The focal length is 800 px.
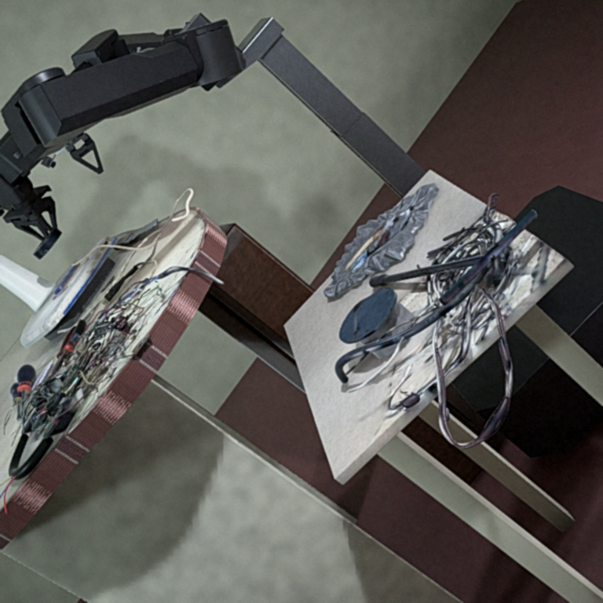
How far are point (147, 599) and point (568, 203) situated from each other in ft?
4.92

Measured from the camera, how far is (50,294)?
1.80 m

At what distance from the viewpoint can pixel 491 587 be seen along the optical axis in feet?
6.14

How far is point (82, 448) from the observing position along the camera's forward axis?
1115 millimetres

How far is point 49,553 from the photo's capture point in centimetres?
131.6

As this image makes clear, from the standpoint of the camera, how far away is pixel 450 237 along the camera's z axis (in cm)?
127.2

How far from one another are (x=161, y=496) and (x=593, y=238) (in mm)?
1251

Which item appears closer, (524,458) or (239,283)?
(239,283)

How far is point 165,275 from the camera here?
1150mm

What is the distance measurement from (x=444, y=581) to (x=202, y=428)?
3.074 ft

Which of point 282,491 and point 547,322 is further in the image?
point 282,491

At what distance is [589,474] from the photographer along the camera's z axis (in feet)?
6.11

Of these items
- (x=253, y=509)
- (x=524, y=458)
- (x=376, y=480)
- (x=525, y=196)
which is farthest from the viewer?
(x=525, y=196)

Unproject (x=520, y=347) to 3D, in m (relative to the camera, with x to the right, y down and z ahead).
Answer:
(0.532, 0.111, 1.940)

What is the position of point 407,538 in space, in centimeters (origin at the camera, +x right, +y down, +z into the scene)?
(29.5, 65.6, 221.7)

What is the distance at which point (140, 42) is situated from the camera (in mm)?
2050

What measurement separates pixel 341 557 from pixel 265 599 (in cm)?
16.1

